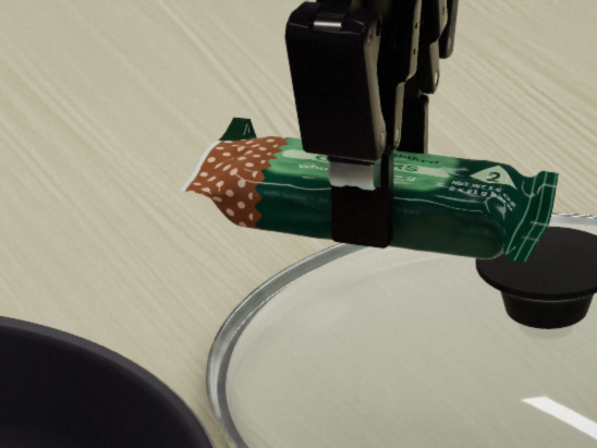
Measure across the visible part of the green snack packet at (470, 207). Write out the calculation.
Actual size ≈ 5.7 cm
Opposite edges: (393, 198), (550, 218)
Size in pixels = √((550 − 393)² + (218 − 198)²) = 158 px
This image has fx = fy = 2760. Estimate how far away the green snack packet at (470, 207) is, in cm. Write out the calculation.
Distance from the camera = focal length × actual size / size in pixels = 2760 × 5.7 / 158 = 99.6 cm
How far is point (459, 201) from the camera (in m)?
0.969
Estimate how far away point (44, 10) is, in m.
1.503
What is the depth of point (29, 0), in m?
1.516
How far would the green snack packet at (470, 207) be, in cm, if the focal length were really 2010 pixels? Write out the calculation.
Distance from the camera = focal length × actual size / size in pixels = 2010 × 5.7 / 158 = 72.5 cm
